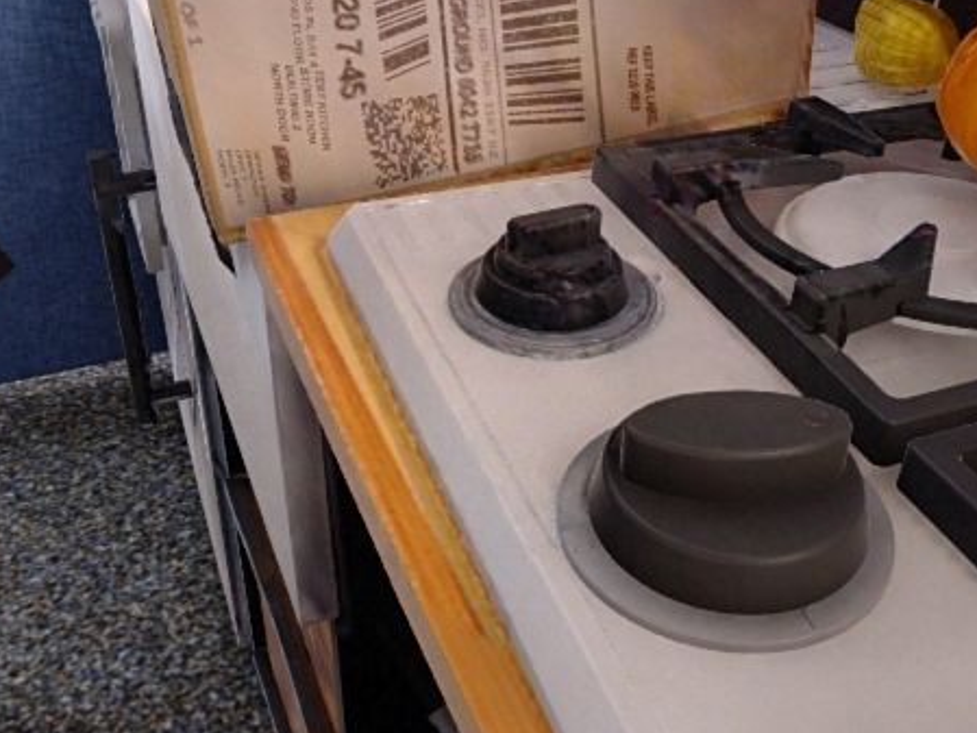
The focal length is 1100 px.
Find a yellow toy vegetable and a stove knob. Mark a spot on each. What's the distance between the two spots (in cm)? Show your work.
Yellow toy vegetable: pixel (899, 46), depth ≈ 41.4 cm
Stove knob: pixel (697, 497), depth ≈ 18.5 cm
Difference in the image plane ≈ 15.7 cm
Depth difference = 41.4 - 18.5 = 22.9 cm
Straight-line distance = √(difference in the image plane² + depth difference²) = √(15.7² + 22.9²) = 27.8 cm
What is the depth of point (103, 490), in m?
1.015
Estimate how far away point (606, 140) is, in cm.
37.0
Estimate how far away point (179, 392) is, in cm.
76.7
